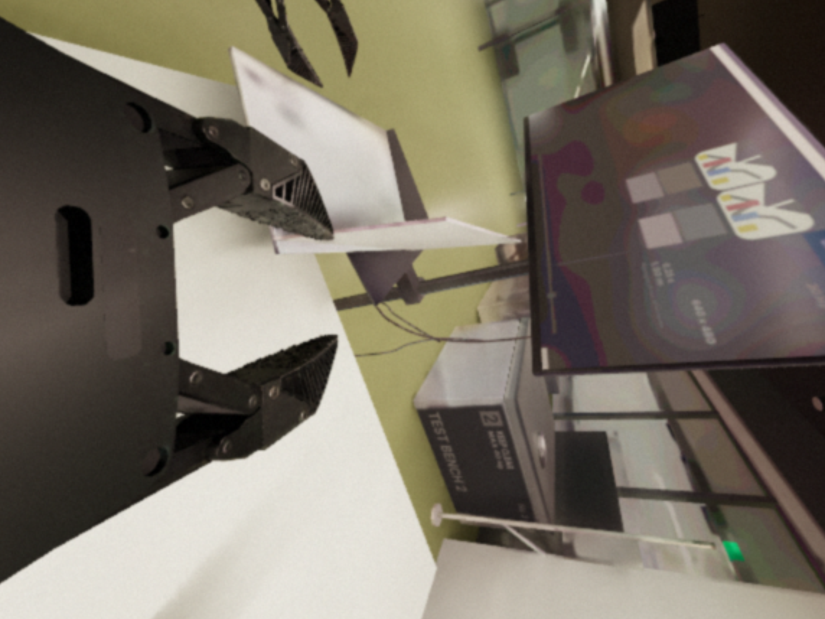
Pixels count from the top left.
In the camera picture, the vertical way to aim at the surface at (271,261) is up.
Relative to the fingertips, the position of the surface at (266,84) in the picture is higher.
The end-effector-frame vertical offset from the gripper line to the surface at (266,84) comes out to 0.28 m up.
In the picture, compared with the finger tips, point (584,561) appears lower.
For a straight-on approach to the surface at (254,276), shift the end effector 0.27 m left and 0.01 m up.
